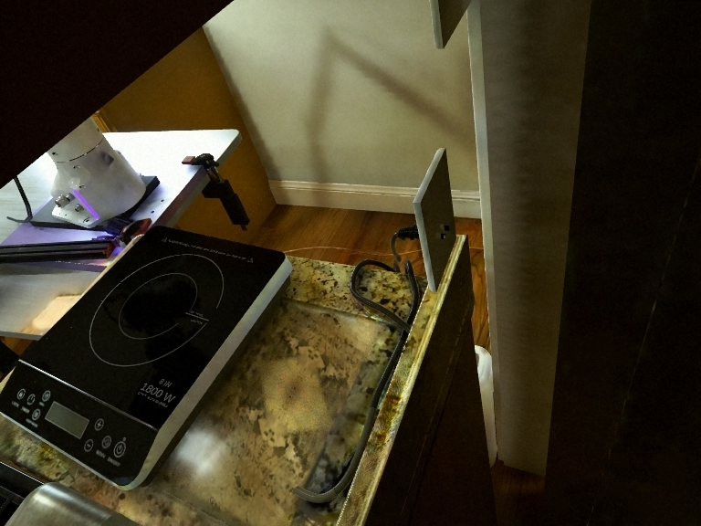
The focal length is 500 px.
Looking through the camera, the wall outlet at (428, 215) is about 45.9 cm away.
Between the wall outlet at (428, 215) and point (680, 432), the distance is 50.0 cm.
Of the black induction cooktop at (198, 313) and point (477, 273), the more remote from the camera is point (477, 273).
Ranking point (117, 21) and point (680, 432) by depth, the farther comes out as point (680, 432).
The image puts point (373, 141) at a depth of 202.0 cm.
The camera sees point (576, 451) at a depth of 83.1 cm.
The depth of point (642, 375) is 60.7 cm.
